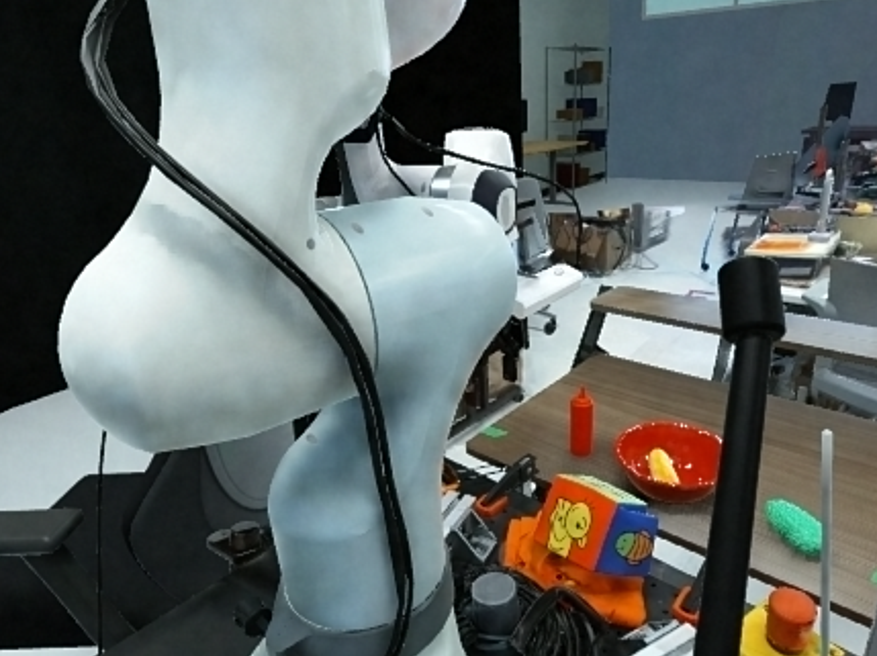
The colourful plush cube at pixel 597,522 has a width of 11.7 centimetres.
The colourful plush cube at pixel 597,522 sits 58.9 centimetres from the camera.
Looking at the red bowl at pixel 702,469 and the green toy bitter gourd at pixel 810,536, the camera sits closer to the green toy bitter gourd.
